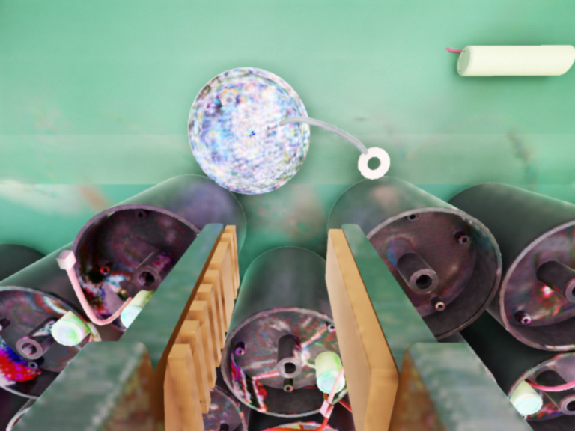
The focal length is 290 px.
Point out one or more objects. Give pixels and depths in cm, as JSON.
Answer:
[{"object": "battery", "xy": [511, 60], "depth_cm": 16.6}, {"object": "speckled round disc", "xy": [239, 121], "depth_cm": 18.4}]

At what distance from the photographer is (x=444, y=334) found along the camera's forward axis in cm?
15.3

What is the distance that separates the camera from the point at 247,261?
0.232 m

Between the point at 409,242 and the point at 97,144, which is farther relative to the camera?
the point at 97,144

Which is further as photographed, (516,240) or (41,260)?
(41,260)

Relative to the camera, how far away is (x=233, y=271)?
0.065m

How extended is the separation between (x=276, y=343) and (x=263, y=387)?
33 millimetres

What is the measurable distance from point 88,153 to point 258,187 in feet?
0.408

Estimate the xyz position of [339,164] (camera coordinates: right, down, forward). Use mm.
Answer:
(37, -36, 207)

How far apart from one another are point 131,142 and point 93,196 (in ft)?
0.174

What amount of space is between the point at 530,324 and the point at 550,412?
75 mm

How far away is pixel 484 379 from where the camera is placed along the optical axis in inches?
1.06

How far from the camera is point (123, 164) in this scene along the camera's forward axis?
0.209m

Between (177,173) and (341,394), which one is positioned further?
(177,173)

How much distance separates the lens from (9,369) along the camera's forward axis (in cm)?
17.4

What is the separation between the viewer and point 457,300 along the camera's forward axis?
0.536 feet

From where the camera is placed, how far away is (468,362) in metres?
0.029

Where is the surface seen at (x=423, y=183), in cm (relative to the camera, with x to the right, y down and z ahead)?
(9.7, -2.3, 21.1)
